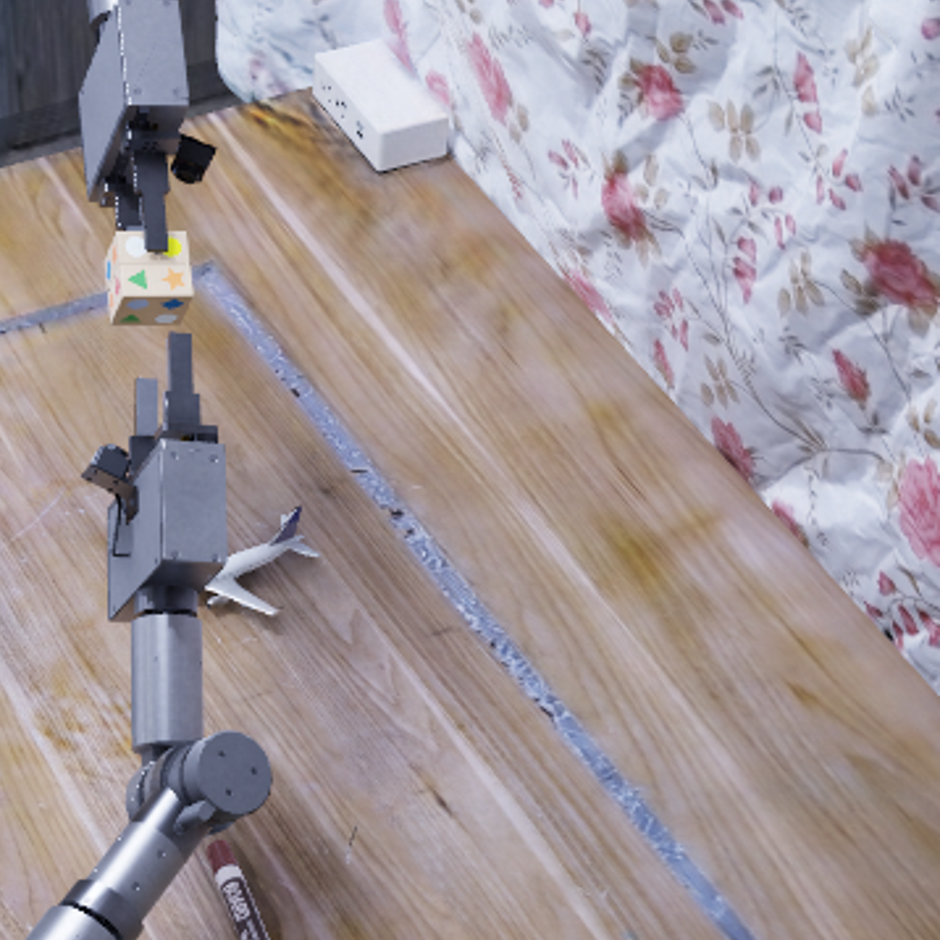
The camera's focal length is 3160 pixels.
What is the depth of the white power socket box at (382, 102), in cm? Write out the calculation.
True size ≈ 8.4 cm
Endpoints: (344, 136), (413, 76)
Size in pixels = √((413 − 344)² + (136 − 76)²) = 91 px
Distance from the camera = focal length × true size / size in pixels = 3160 × 8.4 / 91 = 291.7 cm
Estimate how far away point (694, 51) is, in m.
2.374
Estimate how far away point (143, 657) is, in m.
2.089
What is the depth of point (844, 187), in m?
2.256
